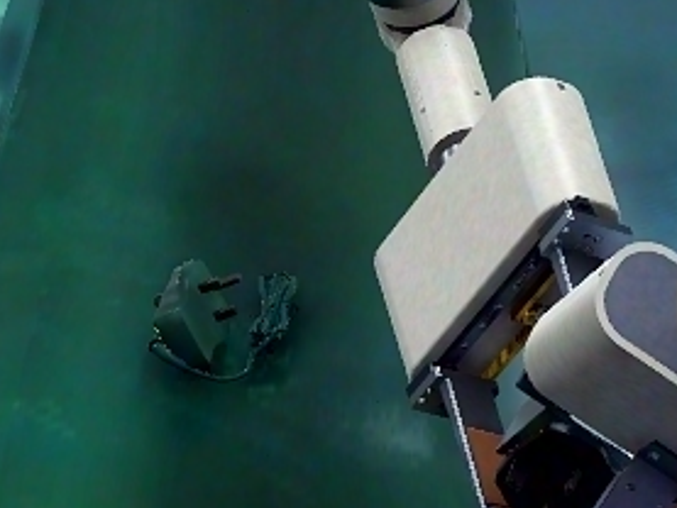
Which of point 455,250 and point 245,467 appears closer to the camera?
point 455,250

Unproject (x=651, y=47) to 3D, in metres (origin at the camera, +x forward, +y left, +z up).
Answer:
(2.029, -0.246, 0.163)

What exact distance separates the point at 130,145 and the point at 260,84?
0.138 meters

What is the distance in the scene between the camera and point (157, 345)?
1.600 meters

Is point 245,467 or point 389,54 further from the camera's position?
point 389,54

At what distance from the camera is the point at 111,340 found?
167.8 cm

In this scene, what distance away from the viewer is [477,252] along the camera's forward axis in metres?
1.249

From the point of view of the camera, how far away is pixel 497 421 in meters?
1.260

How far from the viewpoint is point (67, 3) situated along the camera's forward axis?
2.181m

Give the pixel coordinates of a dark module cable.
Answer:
[279,308]

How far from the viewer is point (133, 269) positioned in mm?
1761

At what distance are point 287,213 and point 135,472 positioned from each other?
33.9cm

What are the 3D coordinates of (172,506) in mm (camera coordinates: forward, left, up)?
(1504, 98, -149)

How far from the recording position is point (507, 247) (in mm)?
1228

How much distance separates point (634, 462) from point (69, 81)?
1.053m

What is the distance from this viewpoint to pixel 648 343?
100.8 centimetres

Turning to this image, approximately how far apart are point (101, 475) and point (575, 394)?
540 millimetres

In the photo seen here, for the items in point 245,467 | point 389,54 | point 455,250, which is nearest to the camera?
point 455,250
